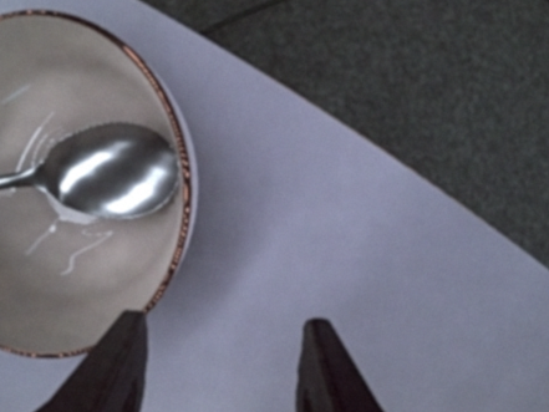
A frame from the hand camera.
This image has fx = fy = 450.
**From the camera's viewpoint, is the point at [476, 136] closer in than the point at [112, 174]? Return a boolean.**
false

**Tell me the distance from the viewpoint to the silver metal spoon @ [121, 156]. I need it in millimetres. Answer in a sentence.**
It's 160 millimeters away.

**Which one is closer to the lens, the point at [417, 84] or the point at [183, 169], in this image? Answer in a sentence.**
That's the point at [183, 169].

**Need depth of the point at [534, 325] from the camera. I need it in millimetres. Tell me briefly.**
193 millimeters from the camera.

